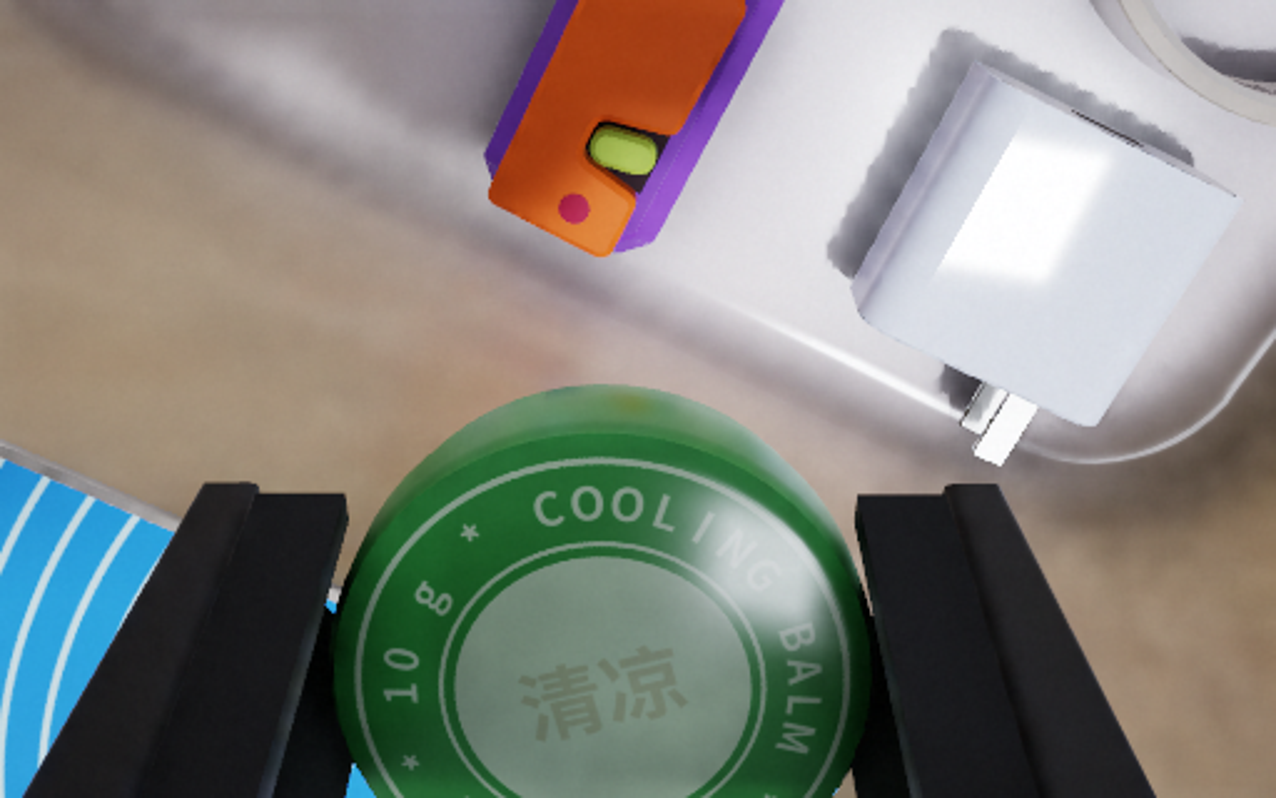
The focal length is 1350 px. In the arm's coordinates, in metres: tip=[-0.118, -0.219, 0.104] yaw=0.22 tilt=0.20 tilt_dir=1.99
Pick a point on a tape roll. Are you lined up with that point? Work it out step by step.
Tape roll: at (1152, 33)
Spot straight below the gripper: (606, 549)
Gap right in the image ≈ 0.079 m
Gap up in the image ≈ 0.033 m
Image right, in the arm's axes = (cos(yaw), sin(yaw)) = (cos(0.22), sin(0.22)) = (0.976, 0.218)
Image up, in the arm's axes = (-sin(yaw), cos(yaw)) = (-0.218, 0.976)
Move = gap right × image right + gap up × image up = 0.079 × (0.976, 0.218) + 0.033 × (-0.218, 0.976) = (0.070, 0.049) m
New position = tip + move = (-0.118, -0.219) + (0.070, 0.049) = (-0.048, -0.170) m
Distance to move = √(0.070² + 0.049²) = 0.085 m
Lined up (within 0.02 m)? 0.085 ≥ 0.02, so no
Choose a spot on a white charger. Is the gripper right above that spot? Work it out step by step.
White charger: at (1008, 183)
Spot straight below the gripper: (606, 549)
Gap right in the image ≈ 0.058 m
Gap up in the image ≈ 0.009 m
Image right, in the arm's axes = (cos(yaw), sin(yaw)) = (cos(0.22), sin(0.22)) = (0.976, 0.218)
Image up, in the arm's axes = (-sin(yaw), cos(yaw)) = (-0.218, 0.976)
Move = gap right × image right + gap up × image up = 0.058 × (0.976, 0.218) + 0.009 × (-0.218, 0.976) = (0.055, 0.021) m
New position = tip + move = (-0.118, -0.219) + (0.055, 0.021) = (-0.063, -0.198) m
Distance to move = √(0.055² + 0.021²) = 0.059 m
Lined up (within 0.02 m)? 0.059 ≥ 0.02, so no
